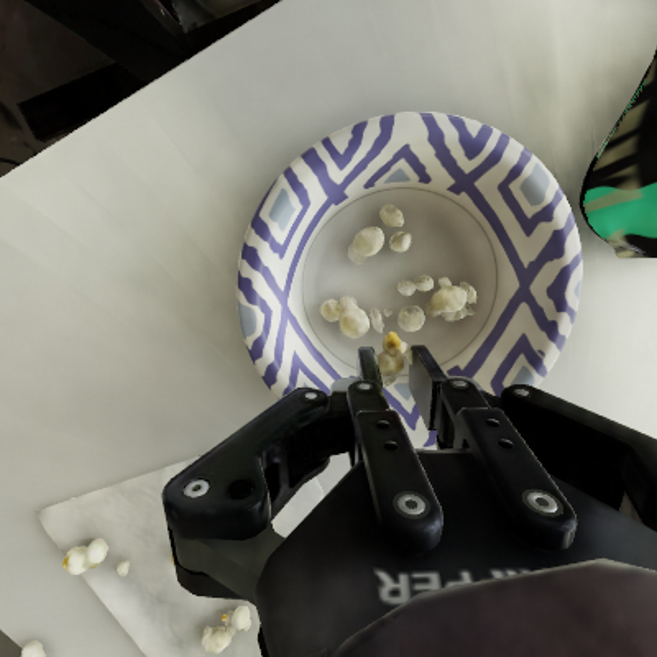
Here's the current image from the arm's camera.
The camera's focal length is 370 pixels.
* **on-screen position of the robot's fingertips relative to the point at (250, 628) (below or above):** Above.
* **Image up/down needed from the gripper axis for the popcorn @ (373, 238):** Up.
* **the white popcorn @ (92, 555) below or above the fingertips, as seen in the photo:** Below.
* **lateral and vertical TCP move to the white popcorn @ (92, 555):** 178 millimetres left / 140 millimetres down.
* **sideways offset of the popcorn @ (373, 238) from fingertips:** 8 millimetres left.
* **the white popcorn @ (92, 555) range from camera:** 235 millimetres.
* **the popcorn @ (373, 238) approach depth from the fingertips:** 15 millimetres.
